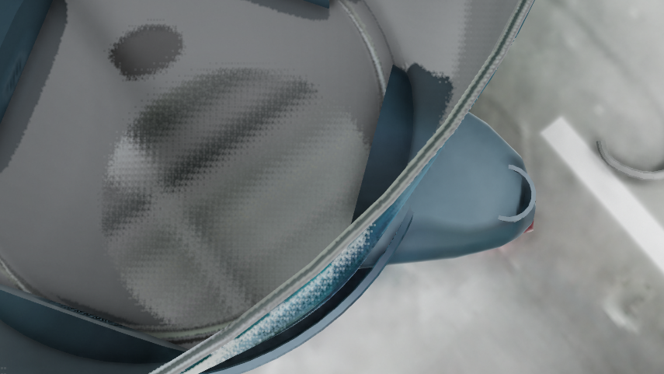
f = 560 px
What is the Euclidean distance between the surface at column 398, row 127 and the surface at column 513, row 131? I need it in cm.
approximately 13.7 cm
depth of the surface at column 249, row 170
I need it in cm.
approximately 33.6 cm
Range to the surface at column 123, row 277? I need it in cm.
approximately 32.2 cm
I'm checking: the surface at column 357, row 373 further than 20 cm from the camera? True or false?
true
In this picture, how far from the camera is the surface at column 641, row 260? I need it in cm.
approximately 39.0 cm
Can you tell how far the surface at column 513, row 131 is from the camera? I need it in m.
approximately 0.410 m
